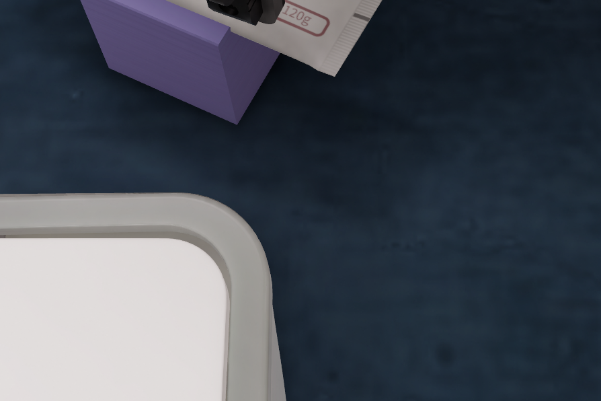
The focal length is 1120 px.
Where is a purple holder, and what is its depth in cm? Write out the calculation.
Position in the image: (148, 27)
Opposite edges: (84, 9), (259, 87)
Size in the image = sqrt((259 - 84)^2 + (87 - 9)^2) = 192 px
True size ≈ 8.8 cm
Distance = focal length * true size / size in the image = 1120 * 8.8 / 192 = 51.3 cm
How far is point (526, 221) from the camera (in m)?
0.486
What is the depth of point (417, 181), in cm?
49.9
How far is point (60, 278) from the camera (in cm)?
31.5
